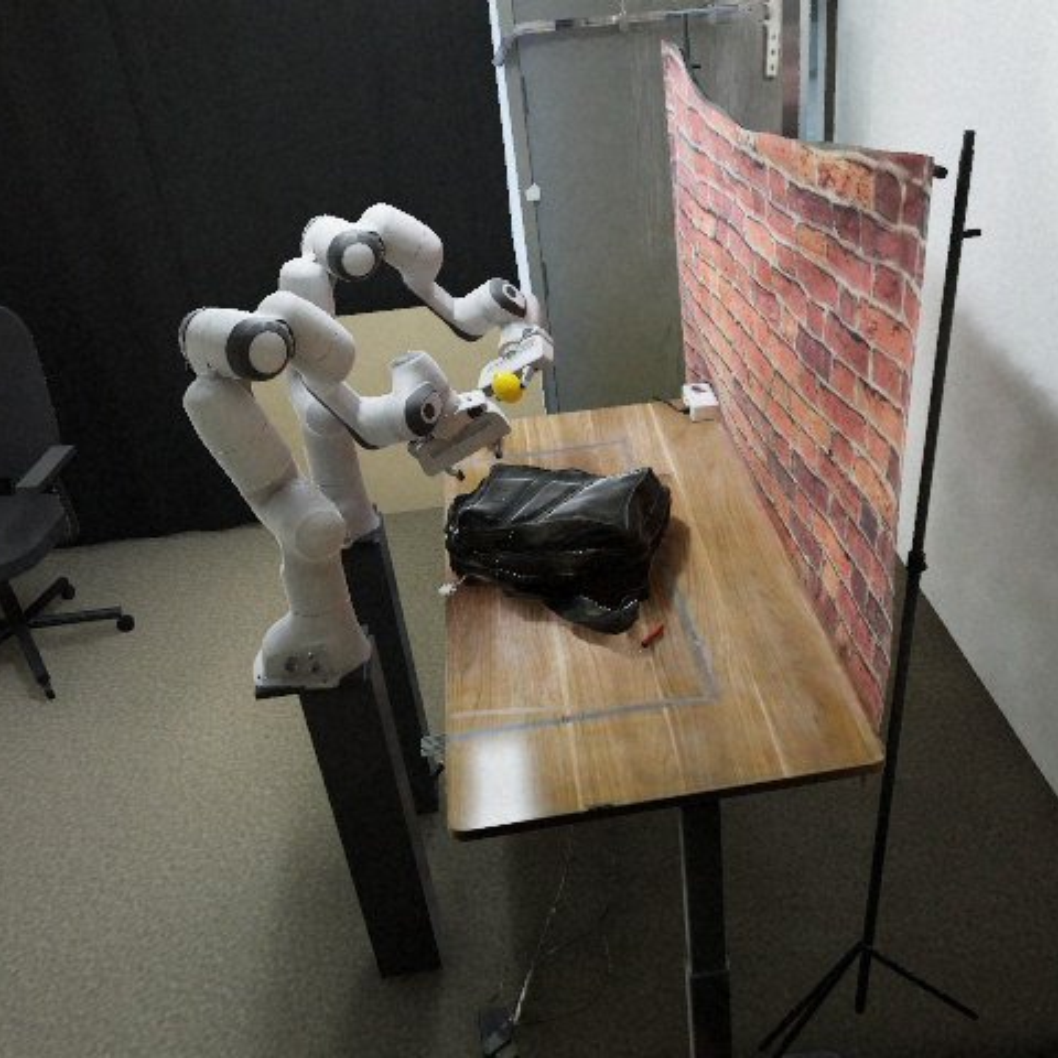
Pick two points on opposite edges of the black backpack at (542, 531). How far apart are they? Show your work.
Actual span ≈ 50.0 cm
Edge pixels: (445, 526), (665, 538)
Apparent span = √((665 - 445)² + (538 - 526)²) = 220 px
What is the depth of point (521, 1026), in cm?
245.6
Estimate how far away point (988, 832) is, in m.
2.838
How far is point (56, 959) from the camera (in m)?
2.685
